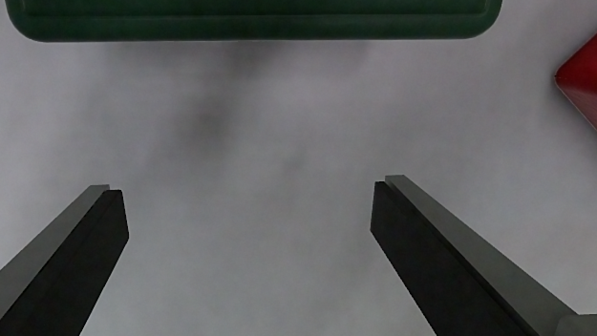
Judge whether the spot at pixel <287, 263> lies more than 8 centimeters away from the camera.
Yes

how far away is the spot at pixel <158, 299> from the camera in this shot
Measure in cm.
About 19.0 centimeters

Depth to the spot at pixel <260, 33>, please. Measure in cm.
About 7.7 centimeters

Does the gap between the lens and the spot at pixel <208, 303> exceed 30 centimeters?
No

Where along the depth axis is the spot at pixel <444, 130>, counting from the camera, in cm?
About 17.9 centimeters

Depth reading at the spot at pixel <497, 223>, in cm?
About 20.4 centimeters

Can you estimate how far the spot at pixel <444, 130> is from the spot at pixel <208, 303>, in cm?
About 14.7 centimeters

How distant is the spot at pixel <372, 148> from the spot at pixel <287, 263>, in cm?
About 7.3 centimeters

